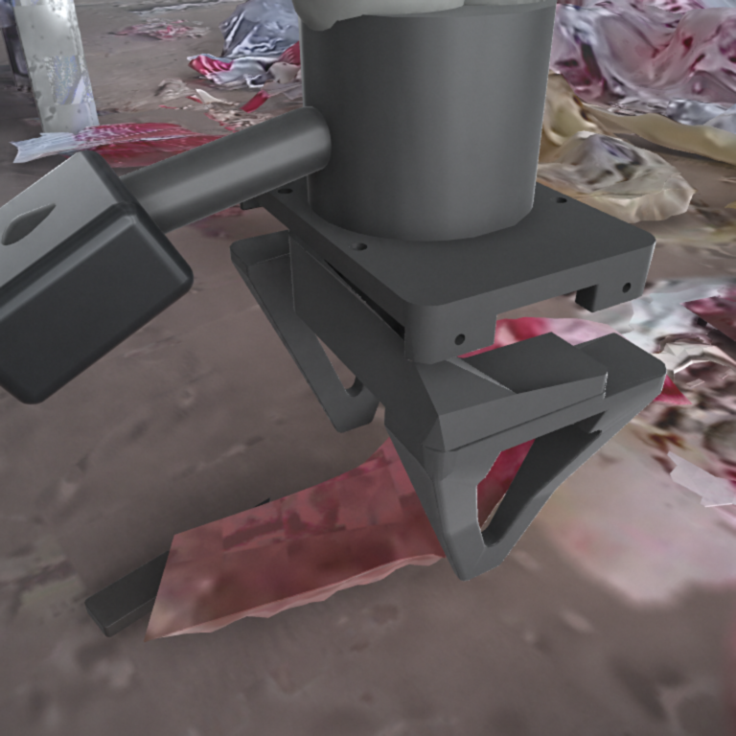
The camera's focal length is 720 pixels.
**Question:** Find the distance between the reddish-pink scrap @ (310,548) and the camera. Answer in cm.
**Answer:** Roughly 21.1 cm.

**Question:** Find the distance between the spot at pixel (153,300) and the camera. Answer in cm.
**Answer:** Roughly 13.9 cm.

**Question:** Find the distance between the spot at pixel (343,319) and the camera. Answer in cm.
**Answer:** Roughly 16.8 cm.

